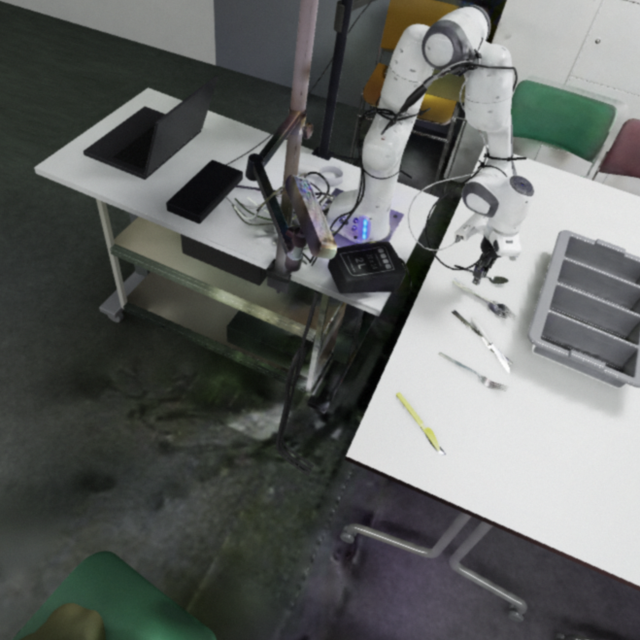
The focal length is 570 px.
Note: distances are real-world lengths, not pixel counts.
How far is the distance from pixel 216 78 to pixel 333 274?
788mm

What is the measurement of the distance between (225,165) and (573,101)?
166.5 centimetres

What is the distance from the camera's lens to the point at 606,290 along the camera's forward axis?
175.7 centimetres

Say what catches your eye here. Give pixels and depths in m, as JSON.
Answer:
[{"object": "grey cutlery holder", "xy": [611, 319], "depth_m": 1.670}, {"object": "black box", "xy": [360, 270], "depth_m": 1.640}, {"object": "green chair", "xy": [565, 122], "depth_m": 2.648}]

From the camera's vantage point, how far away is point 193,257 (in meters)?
2.099

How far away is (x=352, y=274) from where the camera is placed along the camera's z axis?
5.344 ft

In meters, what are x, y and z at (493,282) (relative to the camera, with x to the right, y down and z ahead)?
(0.549, -0.119, 1.796)

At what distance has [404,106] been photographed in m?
1.306

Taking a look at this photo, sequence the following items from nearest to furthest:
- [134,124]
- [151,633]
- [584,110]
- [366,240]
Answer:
[151,633] < [366,240] < [134,124] < [584,110]

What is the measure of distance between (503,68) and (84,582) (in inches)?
60.46

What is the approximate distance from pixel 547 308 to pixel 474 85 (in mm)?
651

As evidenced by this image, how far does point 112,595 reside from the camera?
137.0cm

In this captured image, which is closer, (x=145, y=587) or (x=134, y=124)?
(x=145, y=587)

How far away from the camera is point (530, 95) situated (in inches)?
102.53

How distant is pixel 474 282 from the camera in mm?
1689

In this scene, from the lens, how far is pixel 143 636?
1.326 meters

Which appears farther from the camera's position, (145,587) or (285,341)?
(285,341)

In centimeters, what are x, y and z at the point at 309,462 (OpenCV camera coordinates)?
(-3.9, 52.8, 212.7)
